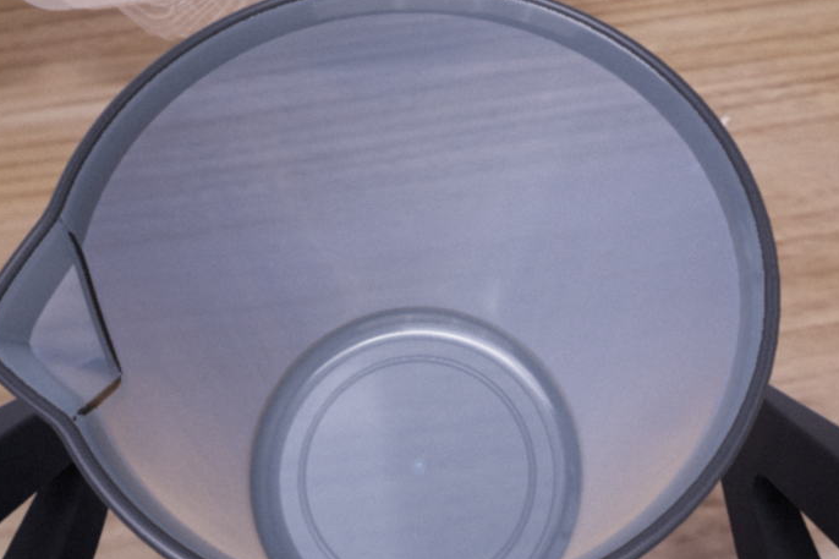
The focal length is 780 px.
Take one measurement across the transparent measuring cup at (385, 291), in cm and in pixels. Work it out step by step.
Actual size ≈ 7.2 cm
Opposite edges: (101, 113), (710, 494)
Size in pixels = √((710 − 101)² + (494 − 113)²) = 718 px
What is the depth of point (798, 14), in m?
0.234
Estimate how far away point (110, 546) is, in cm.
14.9
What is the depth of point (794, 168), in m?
0.203
